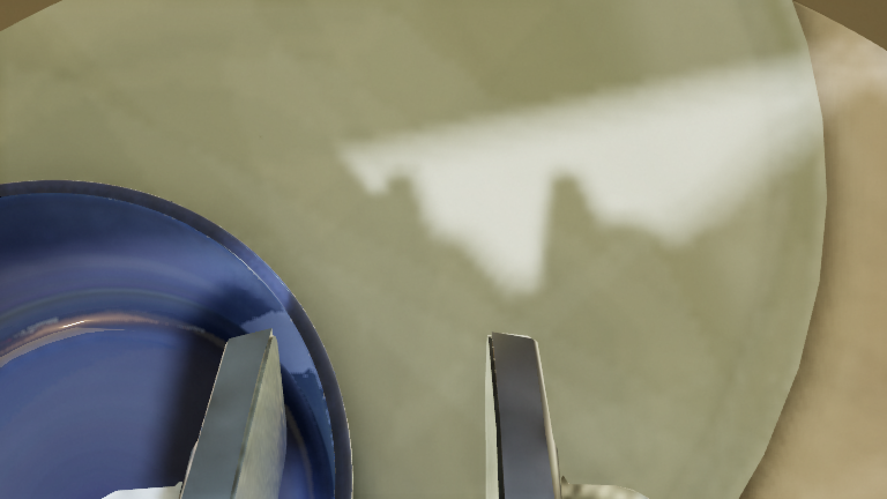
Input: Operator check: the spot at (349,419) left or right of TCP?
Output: left
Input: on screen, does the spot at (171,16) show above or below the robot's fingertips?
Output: above
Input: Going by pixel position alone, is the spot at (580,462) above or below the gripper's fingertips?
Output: below
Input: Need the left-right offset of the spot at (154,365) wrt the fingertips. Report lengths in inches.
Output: left by 2 inches
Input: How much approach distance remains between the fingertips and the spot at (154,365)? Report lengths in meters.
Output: around 0.05 meters
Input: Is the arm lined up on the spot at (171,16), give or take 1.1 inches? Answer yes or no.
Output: no
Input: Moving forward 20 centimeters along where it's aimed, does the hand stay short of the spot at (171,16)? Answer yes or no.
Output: no
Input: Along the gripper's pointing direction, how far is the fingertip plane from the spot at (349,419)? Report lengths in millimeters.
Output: around 49 millimeters
